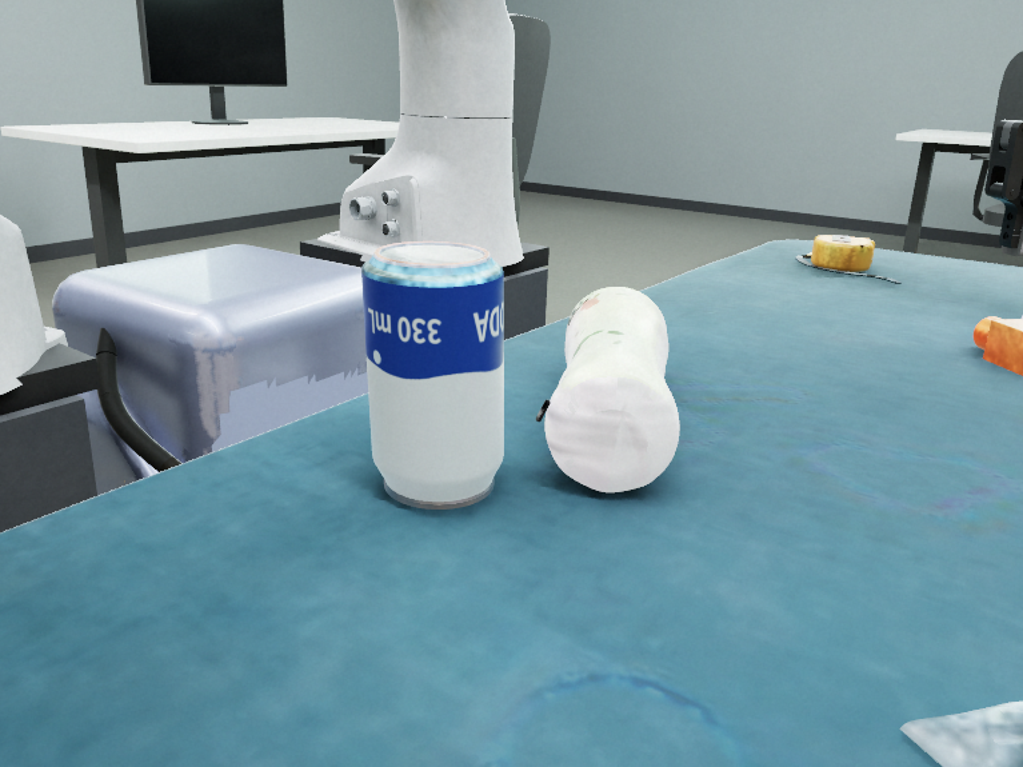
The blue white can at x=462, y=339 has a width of 6.1cm.
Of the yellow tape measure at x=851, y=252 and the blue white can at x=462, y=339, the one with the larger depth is the yellow tape measure.
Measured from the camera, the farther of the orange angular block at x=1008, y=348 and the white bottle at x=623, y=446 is the orange angular block.
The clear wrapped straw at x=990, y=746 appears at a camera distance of 24.9cm.
